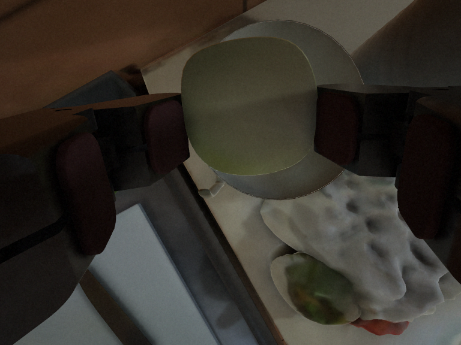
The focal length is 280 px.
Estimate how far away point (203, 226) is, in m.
0.395
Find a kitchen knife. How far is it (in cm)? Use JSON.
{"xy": [96, 299], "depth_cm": 39.8}
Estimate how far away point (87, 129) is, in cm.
7.7
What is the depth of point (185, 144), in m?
0.138
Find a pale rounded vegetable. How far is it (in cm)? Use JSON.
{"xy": [272, 82], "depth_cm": 12.9}
